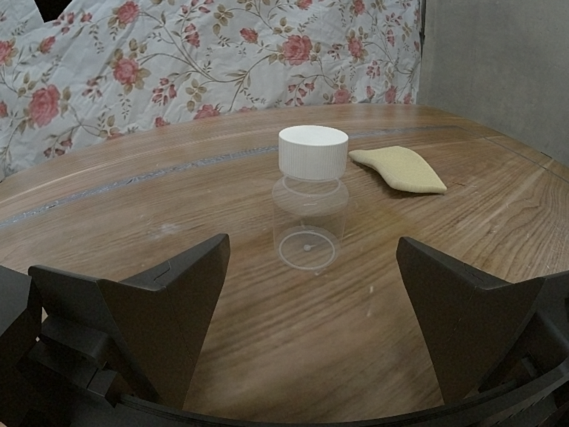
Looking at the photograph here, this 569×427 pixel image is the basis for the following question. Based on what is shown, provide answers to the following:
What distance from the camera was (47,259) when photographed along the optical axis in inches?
6.12

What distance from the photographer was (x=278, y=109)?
583 mm

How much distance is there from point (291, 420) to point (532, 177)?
1.701 ft

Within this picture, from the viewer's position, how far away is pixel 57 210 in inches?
8.70

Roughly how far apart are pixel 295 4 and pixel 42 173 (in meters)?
0.667

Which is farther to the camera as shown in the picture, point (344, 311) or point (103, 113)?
point (103, 113)

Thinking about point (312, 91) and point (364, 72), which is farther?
point (364, 72)

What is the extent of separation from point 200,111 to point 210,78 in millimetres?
77

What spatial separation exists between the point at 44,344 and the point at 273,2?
683 millimetres

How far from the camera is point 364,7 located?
1.817ft

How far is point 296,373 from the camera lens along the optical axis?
10.5 centimetres

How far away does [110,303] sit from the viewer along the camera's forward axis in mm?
40

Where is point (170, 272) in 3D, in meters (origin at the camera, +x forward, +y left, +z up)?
(0.069, 0.033, -0.017)

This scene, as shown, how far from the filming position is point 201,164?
0.996 feet

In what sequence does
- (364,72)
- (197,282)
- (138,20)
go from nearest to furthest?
1. (197,282)
2. (138,20)
3. (364,72)

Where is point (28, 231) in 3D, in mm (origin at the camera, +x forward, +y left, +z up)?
(185, 282, -20)

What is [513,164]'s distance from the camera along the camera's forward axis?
13.86 inches
